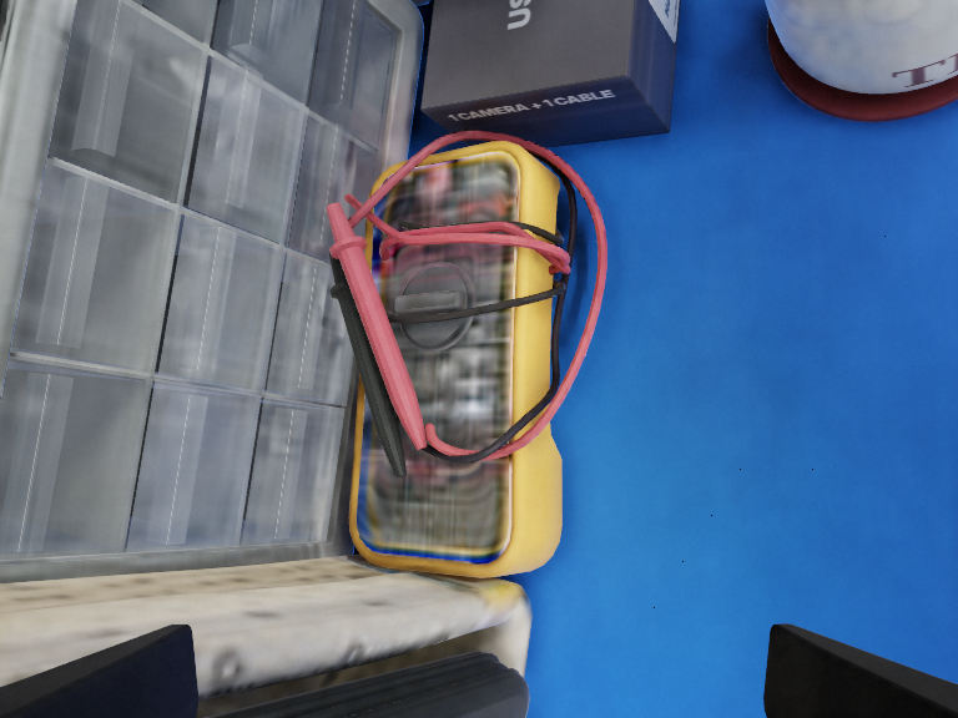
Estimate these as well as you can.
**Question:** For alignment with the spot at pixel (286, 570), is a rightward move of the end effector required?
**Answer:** No.

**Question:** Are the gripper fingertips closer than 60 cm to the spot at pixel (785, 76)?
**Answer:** Yes.

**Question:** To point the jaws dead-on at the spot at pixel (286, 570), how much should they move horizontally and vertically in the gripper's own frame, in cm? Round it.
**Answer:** 7 to the left, then 8 down

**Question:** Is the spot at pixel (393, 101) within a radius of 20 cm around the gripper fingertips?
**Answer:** No.

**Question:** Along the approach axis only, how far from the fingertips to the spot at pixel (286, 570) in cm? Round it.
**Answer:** 17

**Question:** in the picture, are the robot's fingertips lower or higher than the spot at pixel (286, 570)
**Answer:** Lower.

